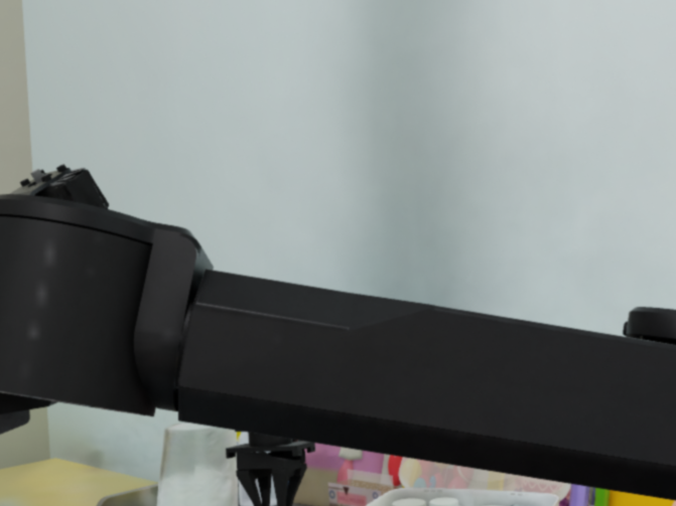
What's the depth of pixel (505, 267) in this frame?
Approximately 1.30 m.

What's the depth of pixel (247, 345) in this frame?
Approximately 0.51 m.

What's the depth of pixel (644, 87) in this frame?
Approximately 1.13 m.

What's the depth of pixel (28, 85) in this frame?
Approximately 2.36 m.

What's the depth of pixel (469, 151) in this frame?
Approximately 1.33 m.

